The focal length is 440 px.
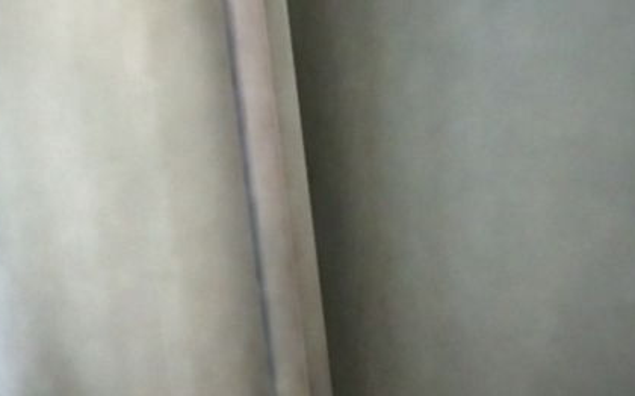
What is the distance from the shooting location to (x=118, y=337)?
0.068 meters

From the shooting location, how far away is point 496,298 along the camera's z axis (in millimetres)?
60

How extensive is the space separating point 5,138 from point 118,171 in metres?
0.024

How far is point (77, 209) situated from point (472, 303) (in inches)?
2.42

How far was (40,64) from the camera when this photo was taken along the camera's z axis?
68 millimetres

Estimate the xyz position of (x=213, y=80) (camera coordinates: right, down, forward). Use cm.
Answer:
(-1.5, -1.7, 6.5)

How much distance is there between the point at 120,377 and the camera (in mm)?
68

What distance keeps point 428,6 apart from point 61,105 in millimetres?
58

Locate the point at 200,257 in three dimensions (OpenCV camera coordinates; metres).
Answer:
(-0.018, 0.009, 0.066)

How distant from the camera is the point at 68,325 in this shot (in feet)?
0.231

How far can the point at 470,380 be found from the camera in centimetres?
6.5

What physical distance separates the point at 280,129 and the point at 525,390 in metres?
0.052

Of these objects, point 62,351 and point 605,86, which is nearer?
point 605,86

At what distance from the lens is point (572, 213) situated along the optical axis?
53 millimetres

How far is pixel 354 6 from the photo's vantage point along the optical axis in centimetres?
8.2

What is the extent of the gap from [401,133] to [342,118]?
0.018 m

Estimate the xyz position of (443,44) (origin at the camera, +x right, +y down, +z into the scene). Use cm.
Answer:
(1.9, -2.3, 6.5)

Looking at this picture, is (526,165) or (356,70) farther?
(356,70)

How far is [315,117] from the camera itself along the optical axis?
100 millimetres

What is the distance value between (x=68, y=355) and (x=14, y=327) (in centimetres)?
1.4
